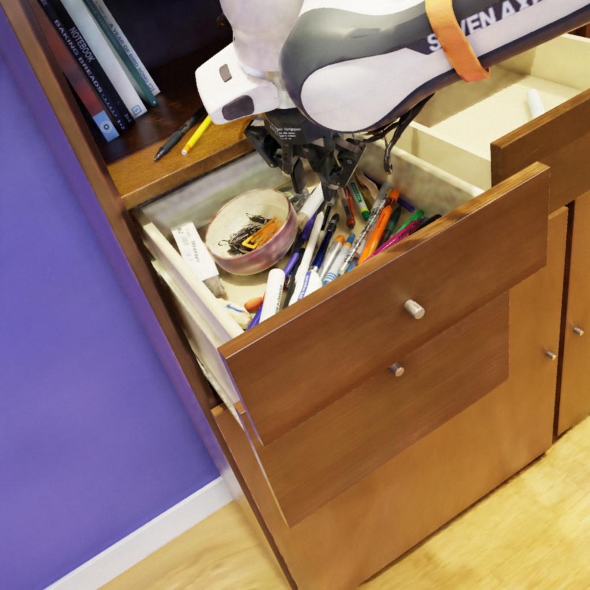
Prompt: Work out how far the point at <302, 575> is from the camera's viewpoint. Use inches. No need to be exact. Write numbers in words.
Response: Fifty inches.

Prompt: From the camera, how far is the point at <80, 222>? Use inches. No need to be exact. Write numbers in words.
Response: Forty-three inches.

Prompt: Tell me the distance from the camera to the black book at pixel <65, 16>. Use inches. No need to be exact. Write numbers in words.
Response: Thirty inches.

Prompt: Is it the point at <303, 200> or the silver pen at pixel <328, 260> that's farther from the camera?
Response: The point at <303, 200>.

Prompt: need distance the black book at pixel <65, 16> to the silver pen at pixel <328, 260>
Use inches. No need to be exact. Write numbers in words.
Response: Seventeen inches.

